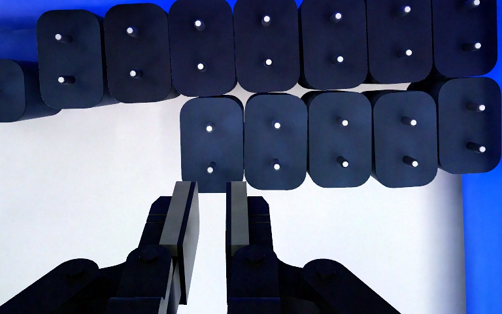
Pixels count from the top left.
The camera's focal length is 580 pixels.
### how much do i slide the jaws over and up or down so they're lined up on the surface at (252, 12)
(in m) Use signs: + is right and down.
0.014, -0.053

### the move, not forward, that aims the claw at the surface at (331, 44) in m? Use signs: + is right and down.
0.043, -0.042

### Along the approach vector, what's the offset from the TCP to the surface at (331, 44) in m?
0.051

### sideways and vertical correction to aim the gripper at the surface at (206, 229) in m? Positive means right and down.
-0.008, 0.053

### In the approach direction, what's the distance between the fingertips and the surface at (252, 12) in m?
0.056

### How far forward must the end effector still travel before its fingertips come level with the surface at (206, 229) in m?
0.065

